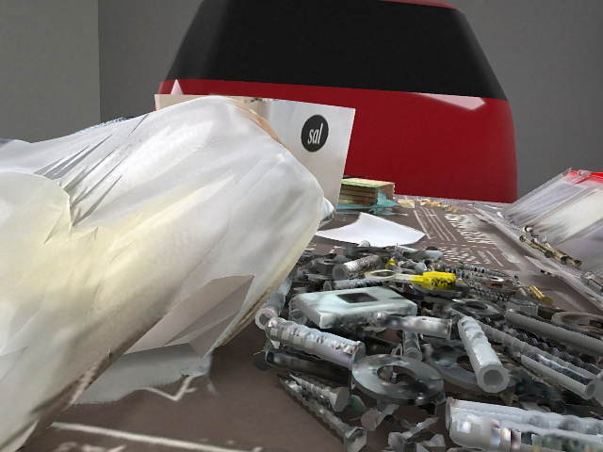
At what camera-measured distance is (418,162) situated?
1.91 metres

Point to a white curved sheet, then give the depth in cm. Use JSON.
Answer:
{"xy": [368, 226], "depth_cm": 39.8}

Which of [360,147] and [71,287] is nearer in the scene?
[71,287]

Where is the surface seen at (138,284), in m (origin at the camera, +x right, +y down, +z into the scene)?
(-0.047, 0.017, 0.142)

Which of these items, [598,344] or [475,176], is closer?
[598,344]

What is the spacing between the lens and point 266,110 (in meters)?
0.31

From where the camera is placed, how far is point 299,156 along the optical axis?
0.35 metres

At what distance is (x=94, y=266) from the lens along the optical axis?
0.455 feet

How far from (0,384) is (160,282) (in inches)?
1.85

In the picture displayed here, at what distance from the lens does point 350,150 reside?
1.89 m

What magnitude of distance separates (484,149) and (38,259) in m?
2.02

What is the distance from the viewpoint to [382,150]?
74.69 inches

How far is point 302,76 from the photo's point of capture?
1931mm

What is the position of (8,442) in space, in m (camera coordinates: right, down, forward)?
(-0.070, 0.052, 0.118)

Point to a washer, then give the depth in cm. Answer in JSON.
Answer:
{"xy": [434, 383], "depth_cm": 13.1}

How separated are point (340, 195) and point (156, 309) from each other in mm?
375

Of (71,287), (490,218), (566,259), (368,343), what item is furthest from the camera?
(490,218)

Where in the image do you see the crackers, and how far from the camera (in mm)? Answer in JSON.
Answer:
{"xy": [350, 192], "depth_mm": 499}

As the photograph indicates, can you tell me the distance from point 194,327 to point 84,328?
0.05 metres

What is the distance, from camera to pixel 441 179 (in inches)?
75.77
